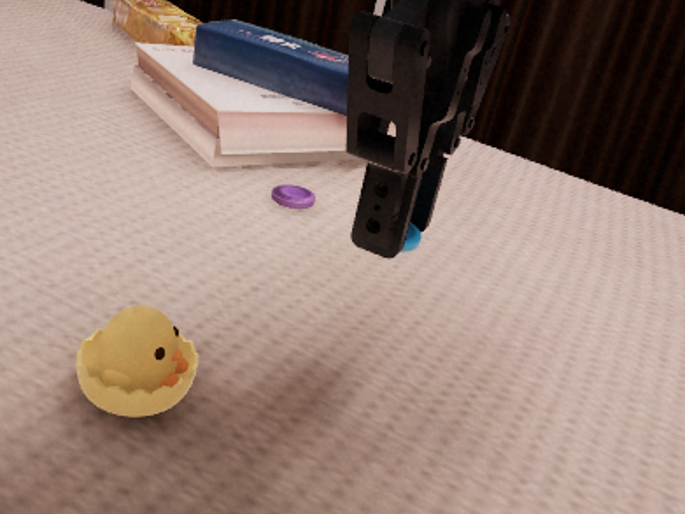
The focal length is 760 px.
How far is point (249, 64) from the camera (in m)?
0.602
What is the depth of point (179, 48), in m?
0.662
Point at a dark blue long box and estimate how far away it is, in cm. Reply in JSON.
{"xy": [295, 57], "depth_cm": 58.7}
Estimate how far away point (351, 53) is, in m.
0.256
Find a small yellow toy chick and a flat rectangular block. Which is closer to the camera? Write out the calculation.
Small yellow toy chick: pixel (134, 332), depth ≈ 28.7 cm
Flat rectangular block: pixel (237, 125), depth ≈ 53.9 cm
Comparison: 28.7 < 53.9
Answer: small yellow toy chick
